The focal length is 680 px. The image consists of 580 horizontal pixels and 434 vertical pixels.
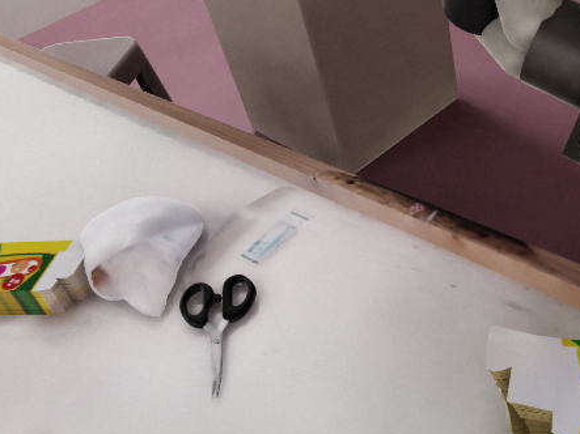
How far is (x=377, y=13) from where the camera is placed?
5.508 feet

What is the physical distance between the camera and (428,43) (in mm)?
1828

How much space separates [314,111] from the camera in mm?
1768

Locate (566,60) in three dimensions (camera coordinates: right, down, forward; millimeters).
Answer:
(159, -90, 373)

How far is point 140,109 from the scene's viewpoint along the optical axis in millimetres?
990

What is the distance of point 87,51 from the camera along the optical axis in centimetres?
170.1

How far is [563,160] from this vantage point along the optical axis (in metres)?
1.660

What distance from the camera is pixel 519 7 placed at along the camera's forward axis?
0.383 meters

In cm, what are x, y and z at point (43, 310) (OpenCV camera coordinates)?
(-24.1, 9.4, 73.6)

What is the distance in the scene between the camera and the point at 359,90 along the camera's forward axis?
1.742 m

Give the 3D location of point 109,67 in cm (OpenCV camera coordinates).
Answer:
(-38.6, -33.1, 159.5)

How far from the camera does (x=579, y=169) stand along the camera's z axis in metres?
1.618
